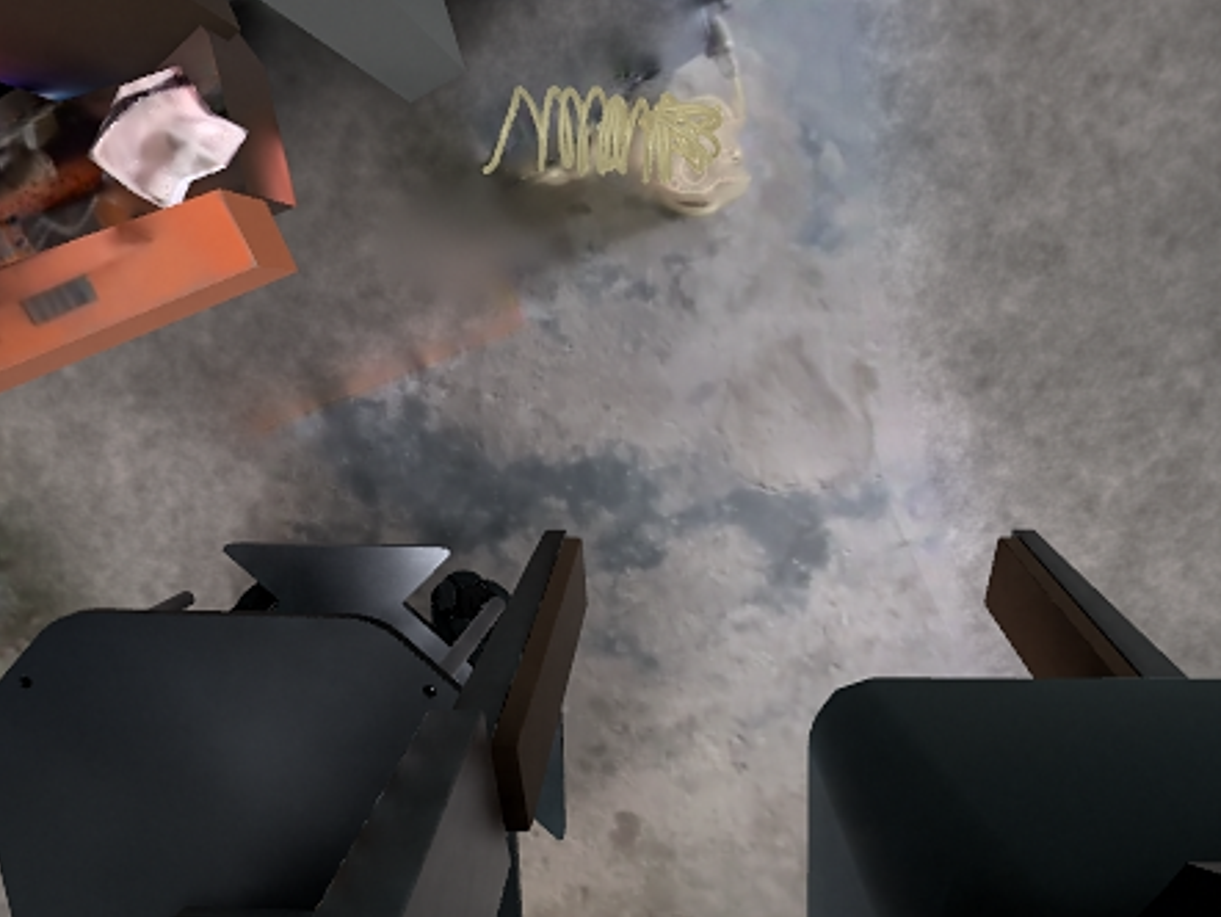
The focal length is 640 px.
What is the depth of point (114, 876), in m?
0.64
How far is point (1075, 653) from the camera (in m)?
0.09
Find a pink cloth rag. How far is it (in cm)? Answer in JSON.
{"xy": [164, 131], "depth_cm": 52.7}
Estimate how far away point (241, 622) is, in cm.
58.1
